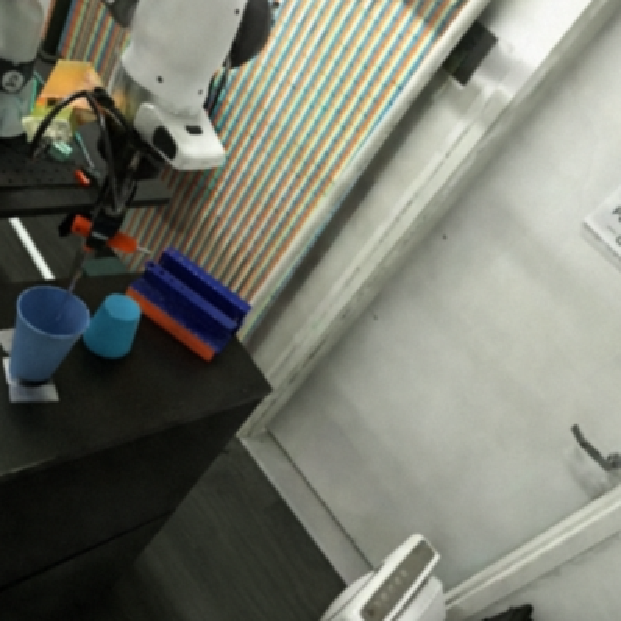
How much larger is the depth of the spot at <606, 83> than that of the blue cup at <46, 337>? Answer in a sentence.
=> Relative to the blue cup at <46, 337>, the spot at <606, 83> is further back by 0.65 m.
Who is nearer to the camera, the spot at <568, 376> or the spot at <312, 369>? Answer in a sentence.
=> The spot at <568, 376> and the spot at <312, 369> differ in depth, and the closer of them is the spot at <568, 376>.
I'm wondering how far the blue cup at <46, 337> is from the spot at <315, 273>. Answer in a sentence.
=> A straight line from the spot at <315, 273> to the blue cup at <46, 337> would be 1.20 m long.
